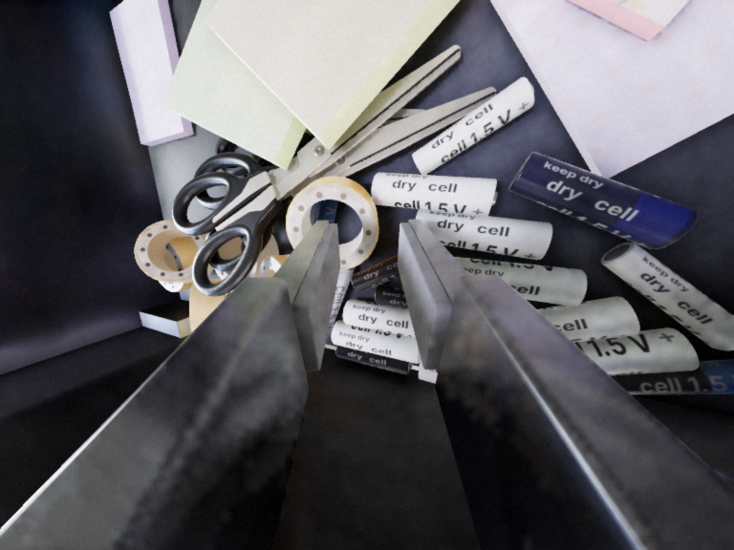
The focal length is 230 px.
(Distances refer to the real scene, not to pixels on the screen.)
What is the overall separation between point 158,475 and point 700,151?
14.2 cm

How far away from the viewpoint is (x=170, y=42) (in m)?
0.140

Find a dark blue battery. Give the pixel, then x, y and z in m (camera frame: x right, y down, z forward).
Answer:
(537, 175), at (0.058, -0.034, 0.079)

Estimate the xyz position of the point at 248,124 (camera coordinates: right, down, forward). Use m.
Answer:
(-0.053, -0.067, 0.104)

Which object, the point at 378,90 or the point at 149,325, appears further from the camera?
the point at 149,325

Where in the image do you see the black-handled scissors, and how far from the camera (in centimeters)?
(251, 192), 11.3 centimeters

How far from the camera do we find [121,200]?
0.548 ft

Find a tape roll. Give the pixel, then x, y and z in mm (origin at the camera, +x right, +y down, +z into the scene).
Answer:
[346,192], at (-8, -34, 95)

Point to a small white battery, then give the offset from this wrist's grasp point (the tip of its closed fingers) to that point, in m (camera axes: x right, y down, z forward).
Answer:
(678, 295), offset (0.100, 0.018, -0.012)

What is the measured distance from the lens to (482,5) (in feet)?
0.281

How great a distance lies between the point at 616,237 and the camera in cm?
8.6

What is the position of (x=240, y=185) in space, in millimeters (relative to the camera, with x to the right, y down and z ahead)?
(-63, -44, 116)

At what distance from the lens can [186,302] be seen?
20.1cm

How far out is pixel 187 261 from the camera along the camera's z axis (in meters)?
0.168

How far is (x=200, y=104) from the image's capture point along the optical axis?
0.369 ft

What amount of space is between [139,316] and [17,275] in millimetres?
63

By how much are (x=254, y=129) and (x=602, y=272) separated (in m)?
0.155

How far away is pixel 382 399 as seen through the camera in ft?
0.361

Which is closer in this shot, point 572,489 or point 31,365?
point 572,489

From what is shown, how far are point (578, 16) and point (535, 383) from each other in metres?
0.116

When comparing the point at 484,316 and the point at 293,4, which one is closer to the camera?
the point at 484,316
